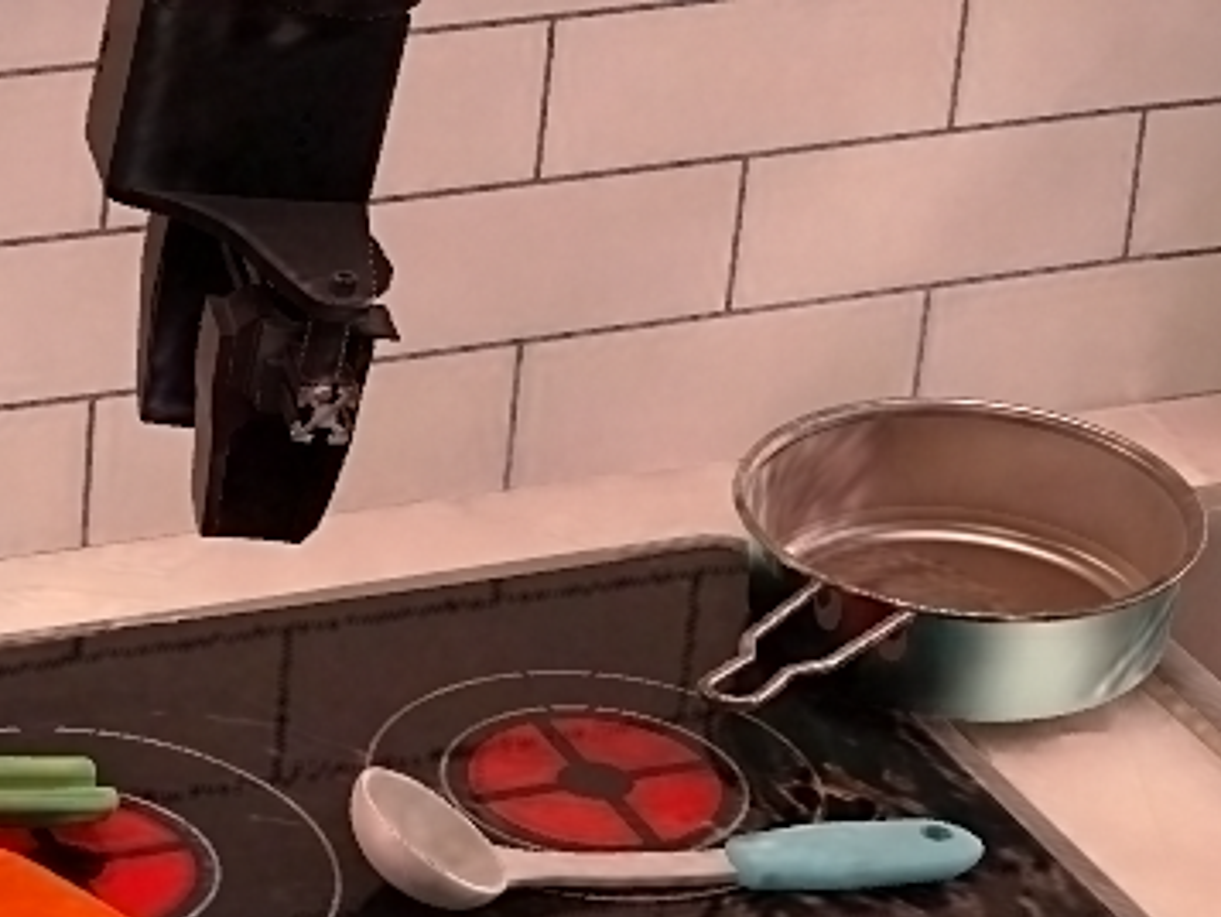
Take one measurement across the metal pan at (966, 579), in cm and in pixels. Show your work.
True span: about 8.9 cm
Edges: (749, 550), (1189, 568)
Apparent span = sqrt((1189 - 749)^2 + (568 - 550)^2) = 440 px
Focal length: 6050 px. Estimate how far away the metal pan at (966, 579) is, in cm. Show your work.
Depth = focal length * true span / apparent span = 6050 * 8.9 / 440 = 122.4 cm
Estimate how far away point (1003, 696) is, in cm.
122.6
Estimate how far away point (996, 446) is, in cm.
129.5
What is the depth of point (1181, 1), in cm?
133.1
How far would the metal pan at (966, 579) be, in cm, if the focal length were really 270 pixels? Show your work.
Depth = focal length * true span / apparent span = 270 * 8.9 / 440 = 5.5 cm
